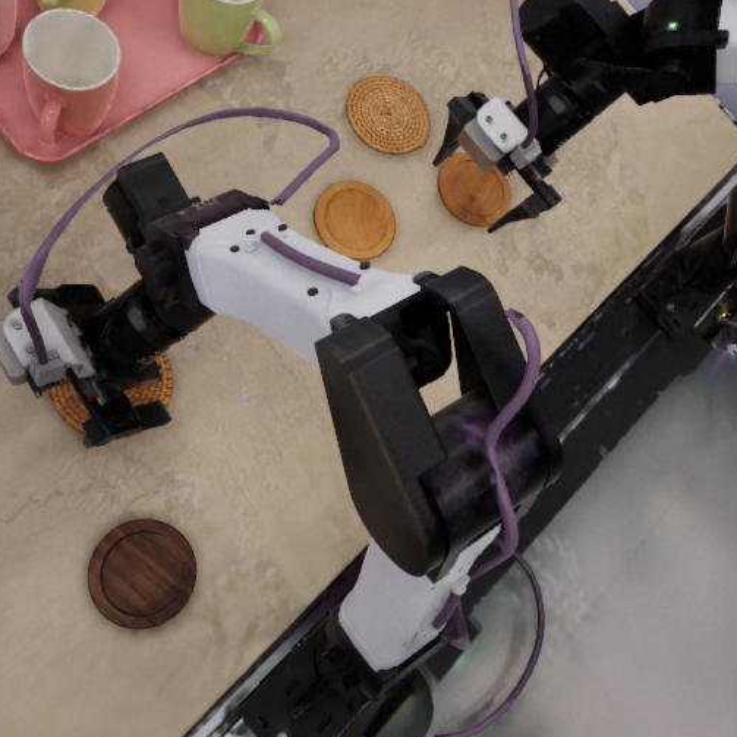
Prompt: Compare the depth of the dark brown coaster located at (157, 586) and the woven tan coaster located at (396, 125); which is closer to the camera?
Response: The dark brown coaster

Prompt: I'd like to know the distance between the dark brown coaster located at (157, 586) and the woven tan coaster located at (396, 125).
Response: Approx. 54.7 cm

Prompt: From the camera's point of view, is point (708, 156) or point (210, 326) farther away?
Response: Point (708, 156)

Prompt: How far do you reckon point (41, 425) is from the plain tan coaster located at (346, 217)?
Response: Approx. 36.7 cm

Prompt: Give an estimate of the distance between point (536, 730) and point (554, 268).
Response: Approx. 48.0 cm

Prompt: How far away does the plain tan coaster located at (346, 217) sit from the point where this was shot?
Response: Approx. 88.1 cm

